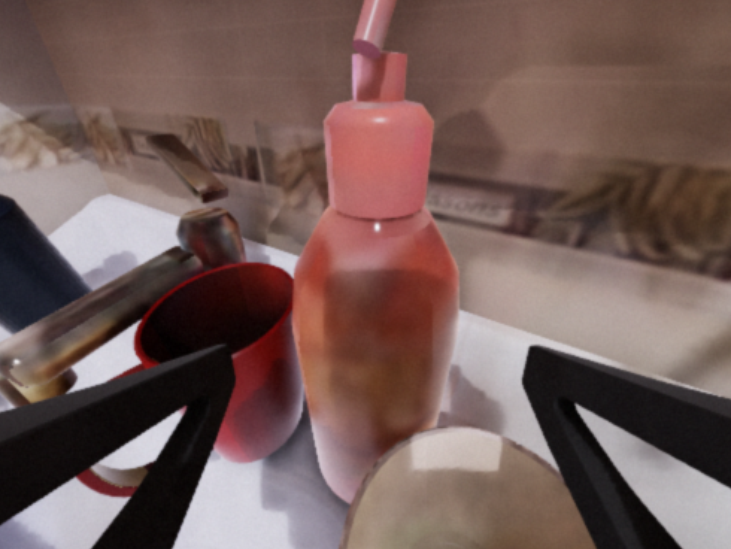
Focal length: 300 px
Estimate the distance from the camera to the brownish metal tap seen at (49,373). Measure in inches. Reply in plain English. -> Roughly 5.1 inches from the viewpoint.
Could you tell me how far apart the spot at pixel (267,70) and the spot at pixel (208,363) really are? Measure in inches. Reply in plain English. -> 7.6 inches
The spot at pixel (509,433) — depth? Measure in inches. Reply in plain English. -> It's about 7.4 inches away.
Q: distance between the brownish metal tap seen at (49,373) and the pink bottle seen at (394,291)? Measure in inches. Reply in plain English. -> Just about 6.1 inches.
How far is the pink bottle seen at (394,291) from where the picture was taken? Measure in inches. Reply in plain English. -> Approximately 3.4 inches.
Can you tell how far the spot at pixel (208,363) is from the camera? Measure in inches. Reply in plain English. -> Approximately 3.0 inches.
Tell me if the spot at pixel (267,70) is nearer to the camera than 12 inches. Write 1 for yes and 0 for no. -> 1
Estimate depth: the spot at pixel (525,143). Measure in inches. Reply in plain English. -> 5.5 inches, roughly.
